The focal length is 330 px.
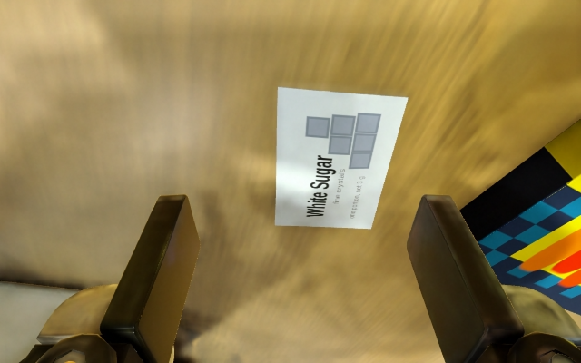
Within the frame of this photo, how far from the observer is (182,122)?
10.0 centimetres

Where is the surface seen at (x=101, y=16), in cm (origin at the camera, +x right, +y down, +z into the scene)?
(-4.5, -3.9, 7.9)

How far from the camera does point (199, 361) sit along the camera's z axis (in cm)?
23.8

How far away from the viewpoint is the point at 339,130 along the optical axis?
3.86 inches

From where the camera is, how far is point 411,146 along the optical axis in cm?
10.5

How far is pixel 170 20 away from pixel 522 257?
0.13m

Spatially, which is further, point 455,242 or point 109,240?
point 109,240

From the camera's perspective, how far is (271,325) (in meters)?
0.20

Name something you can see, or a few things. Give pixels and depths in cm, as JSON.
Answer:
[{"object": "white sugar packet", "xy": [321, 131], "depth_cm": 9.8}]

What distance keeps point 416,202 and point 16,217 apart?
6.06 inches

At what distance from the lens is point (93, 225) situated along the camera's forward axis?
0.439ft

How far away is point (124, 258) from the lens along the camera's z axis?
0.15 m

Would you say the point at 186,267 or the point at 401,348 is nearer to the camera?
the point at 186,267

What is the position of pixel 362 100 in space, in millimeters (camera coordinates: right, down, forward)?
(20, -22, 92)

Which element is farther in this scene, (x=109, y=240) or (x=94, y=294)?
(x=109, y=240)

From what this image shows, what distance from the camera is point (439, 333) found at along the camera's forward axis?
76mm

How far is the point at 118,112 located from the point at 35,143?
0.03 metres

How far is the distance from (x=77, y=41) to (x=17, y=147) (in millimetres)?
48
